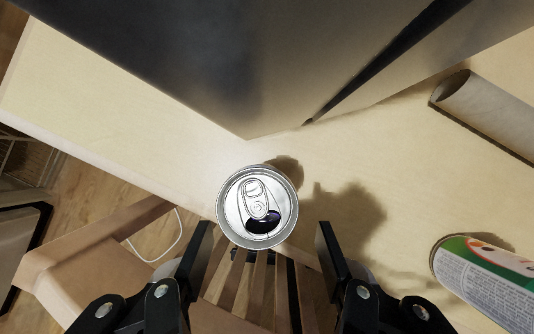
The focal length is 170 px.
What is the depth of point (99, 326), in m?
0.061
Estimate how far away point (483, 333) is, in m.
0.259
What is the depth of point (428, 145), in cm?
25.3
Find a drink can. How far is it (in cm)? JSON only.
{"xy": [261, 215], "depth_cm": 11.4}
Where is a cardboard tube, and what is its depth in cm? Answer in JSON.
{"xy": [469, 92], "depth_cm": 20.8}
